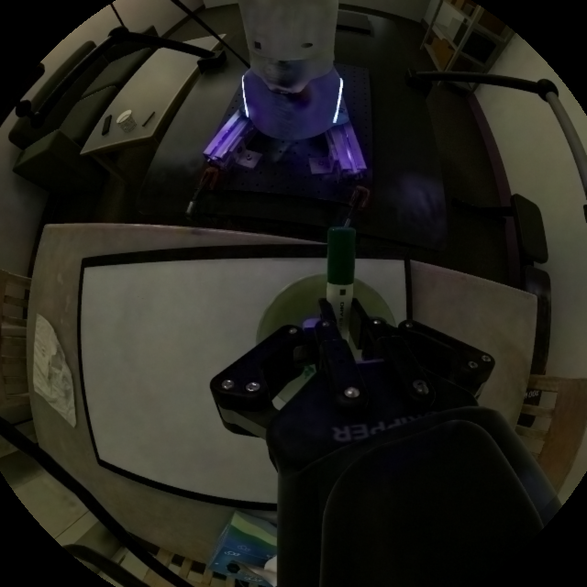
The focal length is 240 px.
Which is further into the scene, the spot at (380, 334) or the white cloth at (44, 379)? The white cloth at (44, 379)
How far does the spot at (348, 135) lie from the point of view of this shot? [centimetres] Around 32.0 cm
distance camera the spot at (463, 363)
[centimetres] Around 8.4 cm
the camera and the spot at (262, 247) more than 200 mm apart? Yes
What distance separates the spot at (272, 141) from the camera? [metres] Around 0.369 m
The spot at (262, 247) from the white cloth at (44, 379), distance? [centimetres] Around 62.0 cm
